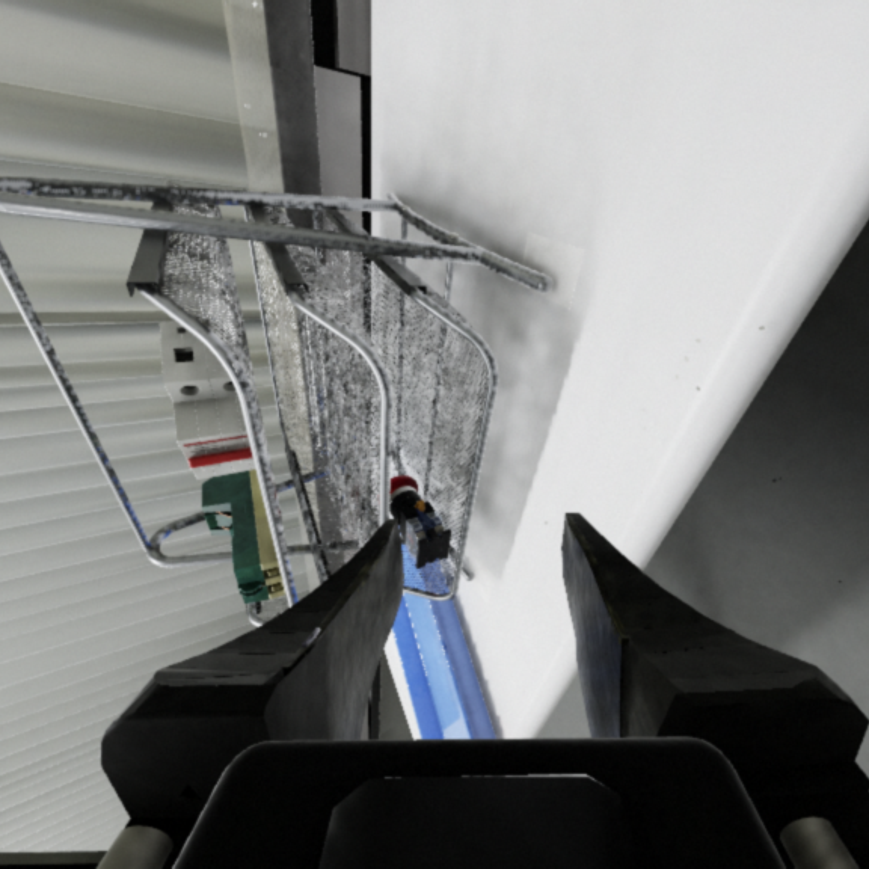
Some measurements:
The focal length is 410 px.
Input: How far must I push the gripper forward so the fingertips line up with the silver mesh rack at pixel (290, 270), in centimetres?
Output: ~11.8 cm
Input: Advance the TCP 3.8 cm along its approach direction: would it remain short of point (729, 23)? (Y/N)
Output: Y
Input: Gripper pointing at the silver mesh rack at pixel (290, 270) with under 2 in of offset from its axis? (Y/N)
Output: N
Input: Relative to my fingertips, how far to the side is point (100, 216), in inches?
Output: left: 7.4 in
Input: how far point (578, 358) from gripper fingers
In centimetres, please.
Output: ~13.4 cm
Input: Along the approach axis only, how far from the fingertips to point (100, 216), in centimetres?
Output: ~12.4 cm
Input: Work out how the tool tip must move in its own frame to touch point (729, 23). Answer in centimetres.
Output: right: 8.3 cm, up: 15.0 cm and forward: 7.0 cm
